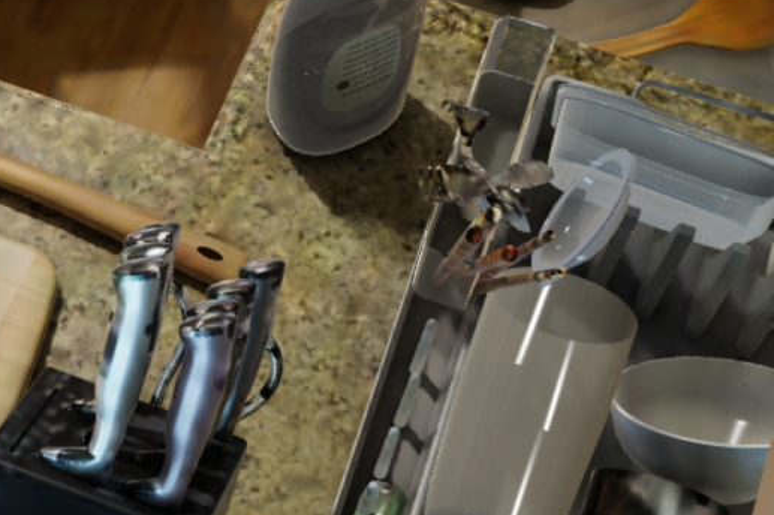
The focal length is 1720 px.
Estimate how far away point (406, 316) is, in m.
1.16
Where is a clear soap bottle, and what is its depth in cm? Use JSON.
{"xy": [360, 65], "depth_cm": 119.8}
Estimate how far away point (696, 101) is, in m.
1.31
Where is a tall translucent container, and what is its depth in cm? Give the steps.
Pixel: (524, 452)
Edges: (455, 393), (597, 441)
Size in pixels = sqrt((597 - 455)^2 + (441 - 393)^2) = 150 px
True size: about 9.1 cm
Distance = focal length * true size / size in pixels = 1720 * 9.1 / 150 = 104.3 cm
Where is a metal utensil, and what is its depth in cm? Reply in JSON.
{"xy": [464, 177], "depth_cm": 100.2}
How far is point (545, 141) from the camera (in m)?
1.26
